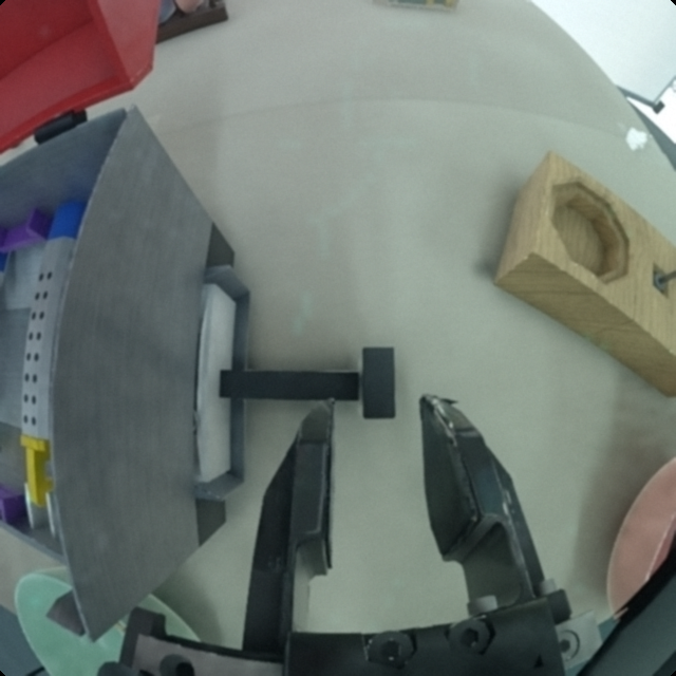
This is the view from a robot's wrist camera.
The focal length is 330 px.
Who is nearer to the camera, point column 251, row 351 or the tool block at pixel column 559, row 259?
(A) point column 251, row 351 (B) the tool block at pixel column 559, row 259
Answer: (B)
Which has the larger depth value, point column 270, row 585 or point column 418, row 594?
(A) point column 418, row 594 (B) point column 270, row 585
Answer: (A)
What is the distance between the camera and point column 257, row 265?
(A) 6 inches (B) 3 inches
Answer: (A)
